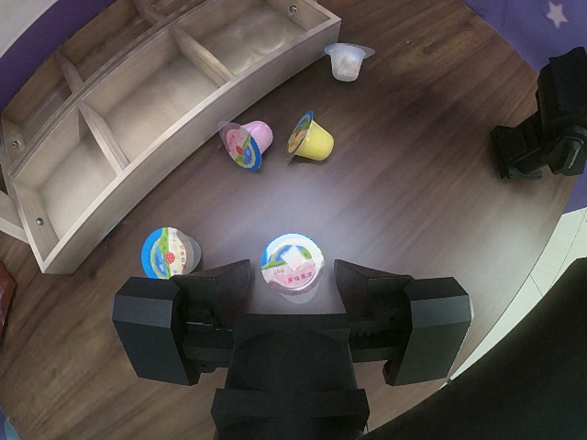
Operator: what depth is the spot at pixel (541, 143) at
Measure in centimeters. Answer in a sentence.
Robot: It's 19.8 cm away.
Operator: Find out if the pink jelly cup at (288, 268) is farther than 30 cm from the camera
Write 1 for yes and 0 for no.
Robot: 0
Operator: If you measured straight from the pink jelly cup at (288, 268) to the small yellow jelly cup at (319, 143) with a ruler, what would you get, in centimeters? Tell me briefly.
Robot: Approximately 11.0 cm.
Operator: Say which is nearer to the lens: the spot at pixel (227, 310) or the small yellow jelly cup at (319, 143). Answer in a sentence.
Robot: The nearer one is the spot at pixel (227, 310).
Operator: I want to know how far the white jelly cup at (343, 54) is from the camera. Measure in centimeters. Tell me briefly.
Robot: Around 25.7 cm.
